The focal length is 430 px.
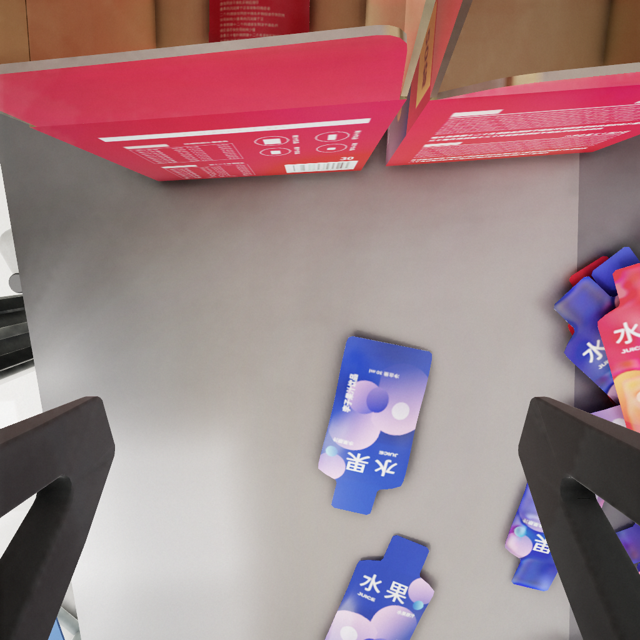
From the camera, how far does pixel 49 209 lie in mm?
305

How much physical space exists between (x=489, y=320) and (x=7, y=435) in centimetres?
31.1

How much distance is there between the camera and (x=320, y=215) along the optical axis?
30.8cm

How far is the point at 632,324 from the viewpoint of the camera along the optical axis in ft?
0.97

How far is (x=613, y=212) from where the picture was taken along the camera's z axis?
0.31 meters

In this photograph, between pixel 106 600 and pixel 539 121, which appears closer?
pixel 539 121

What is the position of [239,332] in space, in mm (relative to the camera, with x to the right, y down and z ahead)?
(-59, 9, 320)

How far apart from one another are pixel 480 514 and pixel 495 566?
0.05m

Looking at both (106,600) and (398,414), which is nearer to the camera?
(398,414)

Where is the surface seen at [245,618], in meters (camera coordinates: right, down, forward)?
(-0.061, 0.244, 0.354)

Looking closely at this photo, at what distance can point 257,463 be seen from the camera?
335mm

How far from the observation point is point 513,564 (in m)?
0.35

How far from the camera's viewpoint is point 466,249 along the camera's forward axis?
1.028ft

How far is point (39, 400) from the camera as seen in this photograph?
3.623 feet

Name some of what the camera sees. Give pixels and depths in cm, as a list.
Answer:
- blue sachet (366, 382): 31.6 cm

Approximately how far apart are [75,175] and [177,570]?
1.018ft

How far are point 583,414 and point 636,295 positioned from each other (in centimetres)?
28.3

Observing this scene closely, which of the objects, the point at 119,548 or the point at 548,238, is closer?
the point at 548,238
